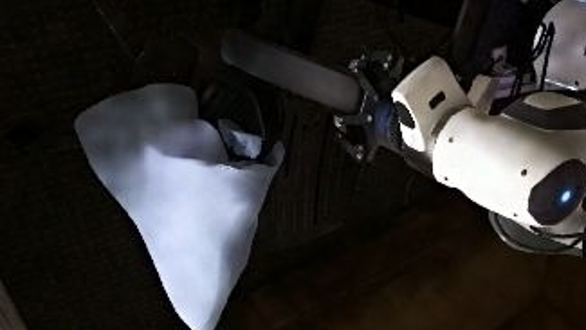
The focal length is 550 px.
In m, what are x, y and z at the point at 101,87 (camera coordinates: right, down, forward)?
(-0.438, -0.181, 1.449)

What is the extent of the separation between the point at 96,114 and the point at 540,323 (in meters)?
1.849

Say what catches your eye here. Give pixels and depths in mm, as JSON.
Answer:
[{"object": "pale blue cloth", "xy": [199, 202], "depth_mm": 681}, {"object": "black chair", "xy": [244, 87], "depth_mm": 846}]

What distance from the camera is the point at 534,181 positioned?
1.500 ft

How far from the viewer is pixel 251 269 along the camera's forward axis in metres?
1.888

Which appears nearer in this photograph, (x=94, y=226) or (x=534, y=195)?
(x=534, y=195)

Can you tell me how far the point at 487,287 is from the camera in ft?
6.107

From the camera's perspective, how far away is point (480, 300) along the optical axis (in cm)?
187.2

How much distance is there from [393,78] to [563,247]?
27.1 centimetres

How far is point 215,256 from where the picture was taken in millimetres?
678

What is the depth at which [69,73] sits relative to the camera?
4.608 ft

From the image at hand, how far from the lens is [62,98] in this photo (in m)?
1.419

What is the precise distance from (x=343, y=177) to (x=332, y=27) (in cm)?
57.9

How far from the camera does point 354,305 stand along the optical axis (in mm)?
1666

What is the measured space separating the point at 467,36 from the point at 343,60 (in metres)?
0.800

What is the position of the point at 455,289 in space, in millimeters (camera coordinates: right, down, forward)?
(555, 419, 1770)
